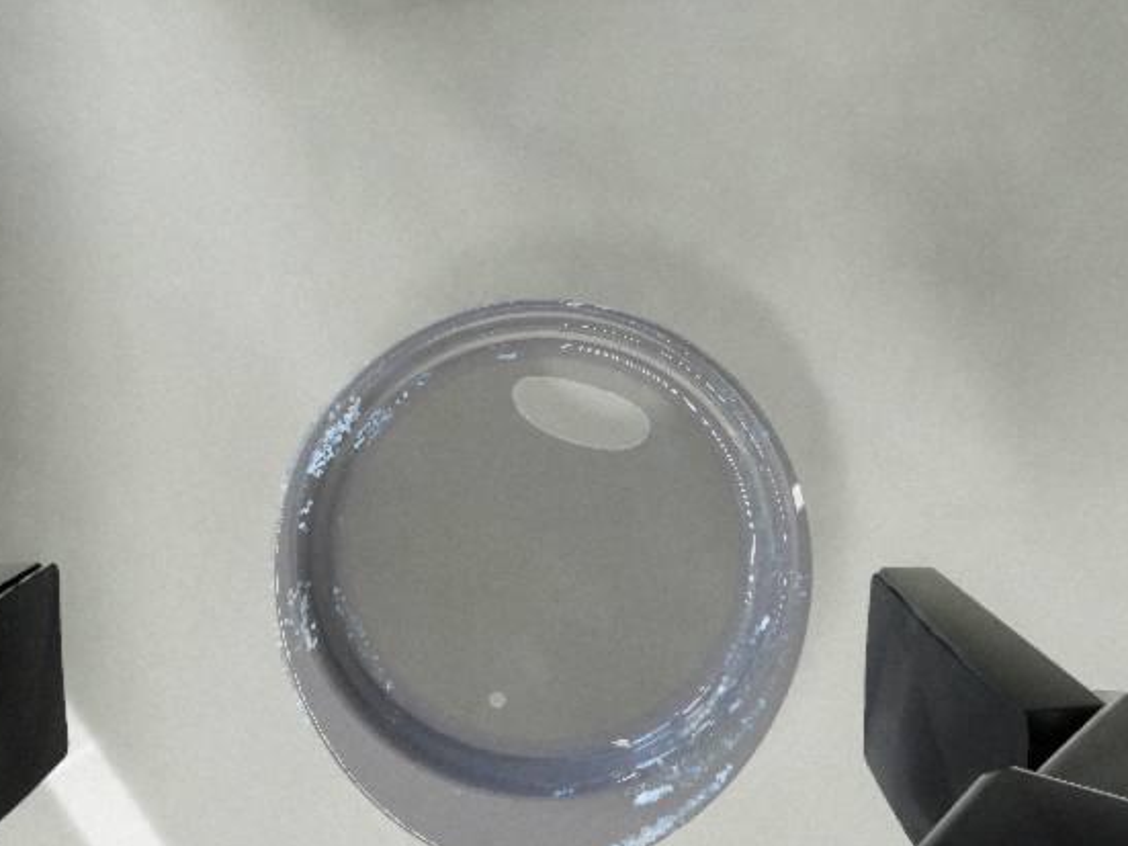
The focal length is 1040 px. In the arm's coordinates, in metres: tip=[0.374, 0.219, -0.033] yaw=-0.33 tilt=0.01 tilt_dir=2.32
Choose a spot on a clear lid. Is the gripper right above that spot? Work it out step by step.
Clear lid: at (387, 498)
Going straight down, the gripper lands at: (492, 550)
Error right in the image ≈ -0.015 m
Error up in the image ≈ 0.007 m
Image right, in the arm's axes = (cos(yaw), sin(yaw)) = (cos(-0.33), sin(-0.33)) = (0.946, -0.324)
Image up, in the arm's axes = (-sin(yaw), cos(yaw)) = (0.324, 0.946)
Move = error right × image right + error up × image up = -0.015 × (0.946, -0.324) + 0.007 × (0.324, 0.946) = (-0.012, 0.011) m
Target = tip + move = (0.374, 0.219) + (-0.012, 0.011) = (0.362, 0.230) m
Length of the move = √((-0.012)² + 0.011²) = 0.016 m
Lined up (within 0.02 m)? 0.016 < 0.02, so yes
